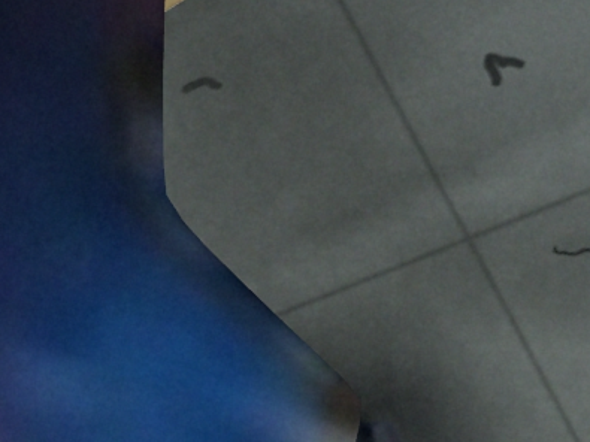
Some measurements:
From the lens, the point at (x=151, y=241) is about 0.121 m away.
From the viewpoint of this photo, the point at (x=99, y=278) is 0.119 m away.
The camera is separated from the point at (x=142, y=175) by 0.121 m.
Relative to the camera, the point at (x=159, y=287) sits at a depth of 0.122 m.
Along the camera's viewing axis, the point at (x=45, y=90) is 0.111 m out.
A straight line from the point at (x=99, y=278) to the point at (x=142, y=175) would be 0.012 m long.
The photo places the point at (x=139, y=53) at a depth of 0.118 m.
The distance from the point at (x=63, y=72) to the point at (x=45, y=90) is 0.003 m.
